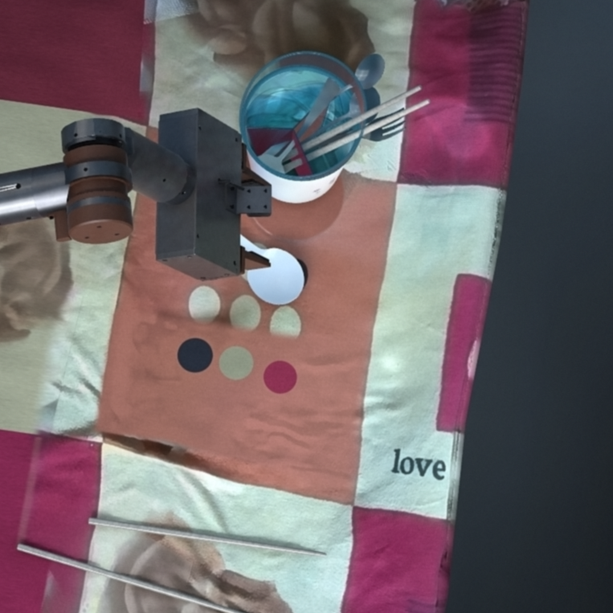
Given the surface at [266, 111] and the surface at [50, 186], the farther one from the lens is the surface at [266, 111].
Given the chopstick at [153, 529] and the surface at [23, 198], the farther one from the lens is the chopstick at [153, 529].
From the viewpoint of this photo, the surface at [296, 79] is 2.16m away.
The real-world distance between the chopstick at [153, 529] and the surface at [300, 550] is approximately 0.15m.
From the viewpoint of this photo, the surface at [300, 550] is 2.11m away.
